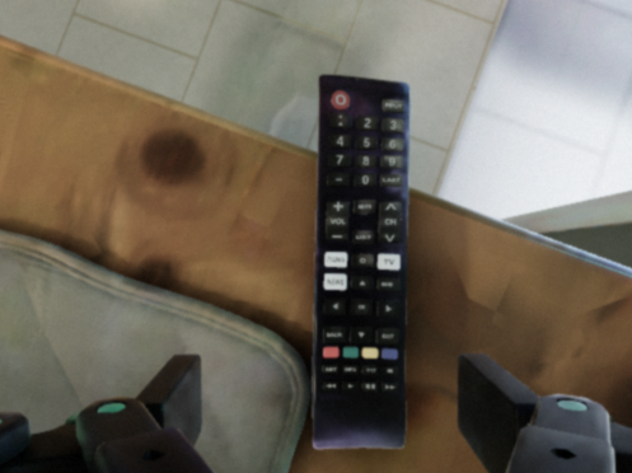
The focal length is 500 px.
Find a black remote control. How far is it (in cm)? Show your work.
Position in the image: (342, 299)
Opposite edges: (358, 447), (363, 77)
Size in pixels = √((363 − 358)² + (447 − 77)²) = 370 px
True size ≈ 17.1 cm
Depth = focal length × true size / size in pixels = 500 × 17.1 / 370 = 23.1 cm
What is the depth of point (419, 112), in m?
1.151
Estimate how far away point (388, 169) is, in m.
0.232
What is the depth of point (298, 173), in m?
0.256
